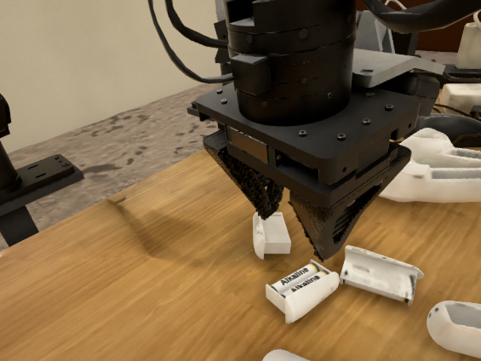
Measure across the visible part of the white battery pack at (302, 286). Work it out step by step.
Actual span ≈ 2.9 cm
Opposite edges: (292, 273), (316, 304)
Apparent span = √((316 - 292)² + (304 - 273)²) = 39 px
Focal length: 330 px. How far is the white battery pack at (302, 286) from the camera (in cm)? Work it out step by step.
Depth = focal length · actual span / apparent span = 330 · 2.9 / 39 = 24.5 cm
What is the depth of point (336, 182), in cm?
14.3
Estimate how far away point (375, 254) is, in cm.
25.9
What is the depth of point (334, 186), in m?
0.141
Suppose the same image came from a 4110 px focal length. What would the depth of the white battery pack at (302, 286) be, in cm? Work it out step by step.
Depth = focal length · actual span / apparent span = 4110 · 2.9 / 39 = 305.6 cm
